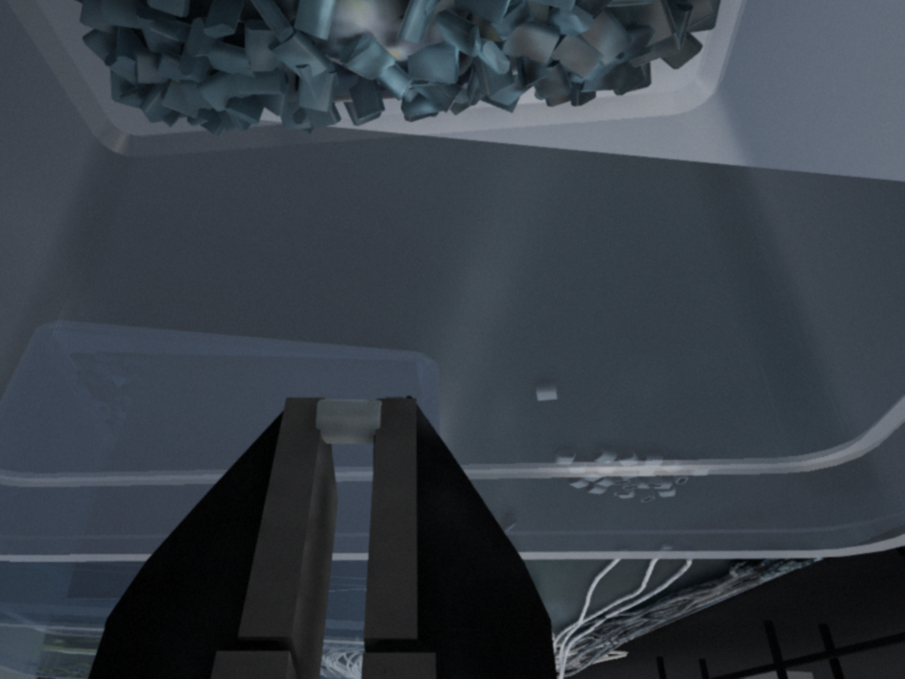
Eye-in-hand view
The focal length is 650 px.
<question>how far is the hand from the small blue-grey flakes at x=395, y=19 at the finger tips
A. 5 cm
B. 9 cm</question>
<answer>B.</answer>
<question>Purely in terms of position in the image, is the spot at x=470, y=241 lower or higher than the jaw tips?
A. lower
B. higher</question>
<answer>B.</answer>
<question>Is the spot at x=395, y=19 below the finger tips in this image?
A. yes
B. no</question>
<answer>B.</answer>
